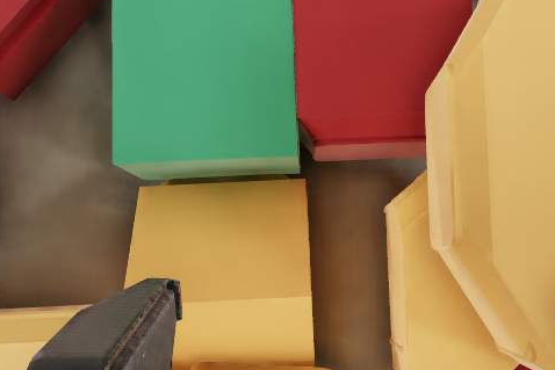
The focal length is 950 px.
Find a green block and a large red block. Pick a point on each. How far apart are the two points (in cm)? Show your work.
Green block: at (190, 66), depth ≈ 16.4 cm
Large red block: at (362, 72), depth ≈ 16.5 cm
Gap across the image ≈ 3.0 cm
Depth gap = 16.5 − 16.4 = 0.1 cm
Distance = √(gap across the image² + depth gap²) = √(3.0² + 0.1²) = 3.0 cm
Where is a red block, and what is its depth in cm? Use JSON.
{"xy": [4, 7], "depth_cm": 17.5}
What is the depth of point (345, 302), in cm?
18.8
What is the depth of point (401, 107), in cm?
16.4
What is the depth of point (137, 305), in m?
0.10
